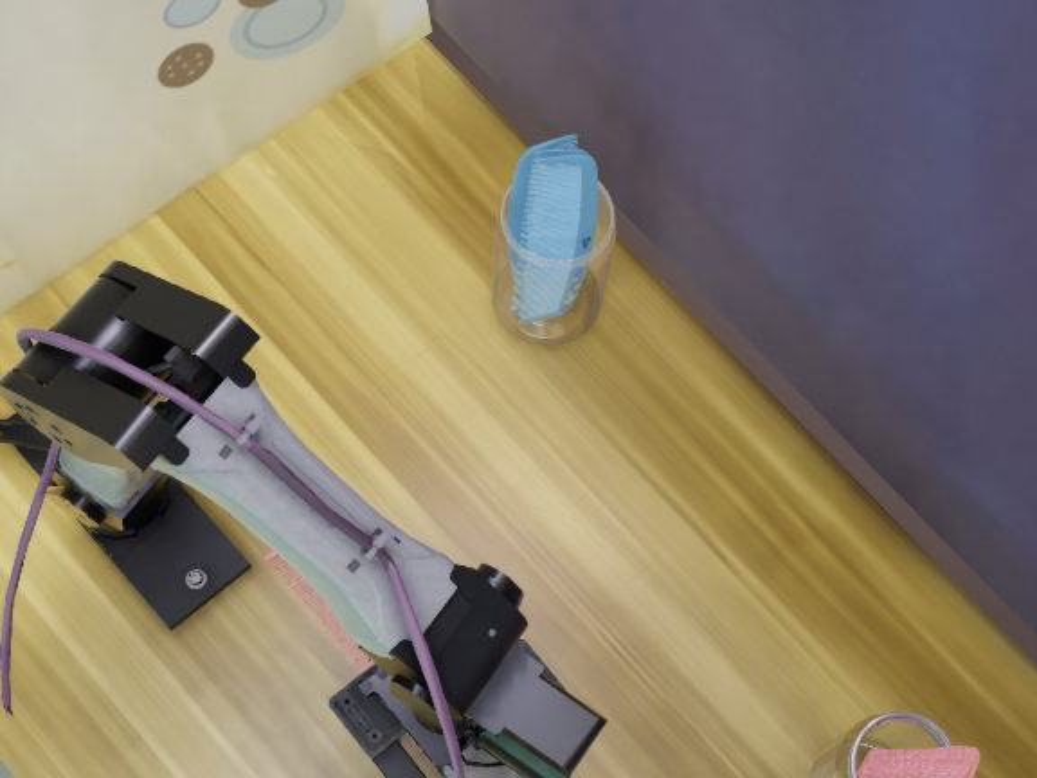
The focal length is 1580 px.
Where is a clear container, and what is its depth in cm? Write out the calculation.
Position in the image: (548, 298)
Edge pixels: (493, 258), (610, 266)
Size in the image = √((610 - 493)² + (266 - 258)²) = 117 px
Physical size ≈ 8.9 cm
Depth = focal length × physical size / size in the image = 1580 × 8.9 / 117 = 120.2 cm
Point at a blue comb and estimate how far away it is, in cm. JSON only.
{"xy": [578, 215], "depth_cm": 120.7}
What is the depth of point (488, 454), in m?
1.258
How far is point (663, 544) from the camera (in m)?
1.251
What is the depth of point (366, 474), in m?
1.238
